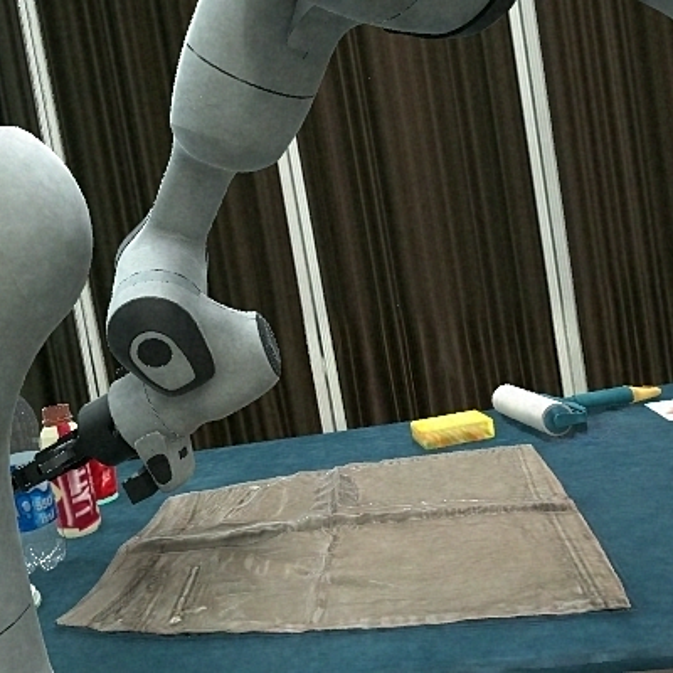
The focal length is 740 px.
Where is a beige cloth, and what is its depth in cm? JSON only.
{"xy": [505, 517], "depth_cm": 74.3}
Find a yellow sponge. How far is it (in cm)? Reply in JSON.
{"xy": [476, 421], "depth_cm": 102.9}
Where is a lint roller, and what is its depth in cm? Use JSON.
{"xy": [539, 406], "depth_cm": 99.7}
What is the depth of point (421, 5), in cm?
45.7
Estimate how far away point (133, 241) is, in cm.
75.8
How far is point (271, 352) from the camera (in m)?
0.72
